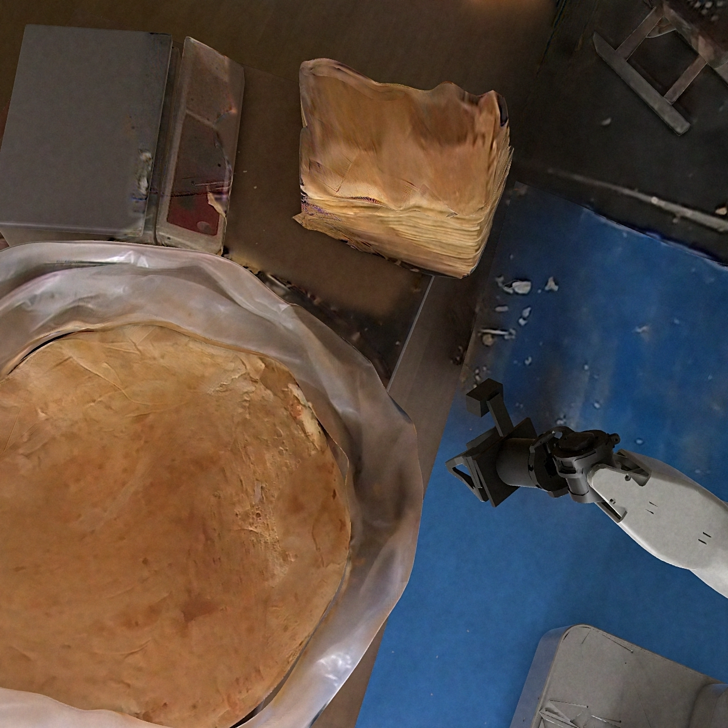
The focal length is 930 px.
Depth reading at the folded flatbread at (384, 167)? Tell me briefly. Answer: 4.4 feet from the camera.
Depth order question: does the scale pan at (54, 140) come after the point at (12, 702) going away from the camera? (yes/no) Answer: Yes.
How much distance separates the camera from the point at (397, 252)? Tell me briefly. Answer: Approximately 4.6 feet.
Report the depth value at the point at (44, 414). Tell me briefly. Answer: Estimated at 4.3 feet.
If you measured straight from the scale pan at (54, 140) to the folded flatbread at (384, 167) with a ruler, what would you get? Tell me briefly. Answer: About 1.6 feet apart.
